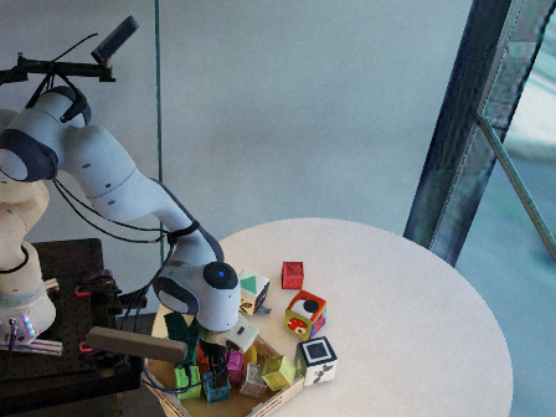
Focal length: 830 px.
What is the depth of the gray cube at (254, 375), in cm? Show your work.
Actual size ≈ 7.6 cm
Opposite edges: (249, 395), (258, 364)
Size in pixels = √((258 - 249)² + (395 - 364)²) = 32 px
Depth = focal length × actual size / size in pixels = 830 × 7.6 / 32 = 197.1 cm
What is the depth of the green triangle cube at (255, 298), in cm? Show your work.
Actual size ≈ 10.4 cm
Opposite edges: (255, 273), (255, 313)
Size in pixels = 313 - 273 = 40 px
Depth = focal length × actual size / size in pixels = 830 × 10.4 / 40 = 215.8 cm
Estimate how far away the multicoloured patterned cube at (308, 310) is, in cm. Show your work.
Actual size ≈ 11.0 cm
Opposite edges: (295, 333), (317, 296)
Size in pixels = √((317 - 295)² + (333 - 296)²) = 43 px
Depth = focal length × actual size / size in pixels = 830 × 11.0 / 43 = 212.3 cm
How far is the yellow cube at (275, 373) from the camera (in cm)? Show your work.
Actual size ≈ 8.2 cm
Opposite edges: (262, 378), (294, 368)
Size in pixels = √((294 - 262)² + (378 - 368)²) = 34 px
Depth = focal length × actual size / size in pixels = 830 × 8.2 / 34 = 200.2 cm
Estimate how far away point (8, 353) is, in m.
2.022
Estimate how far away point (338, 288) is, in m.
2.226
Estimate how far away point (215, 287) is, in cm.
161.9
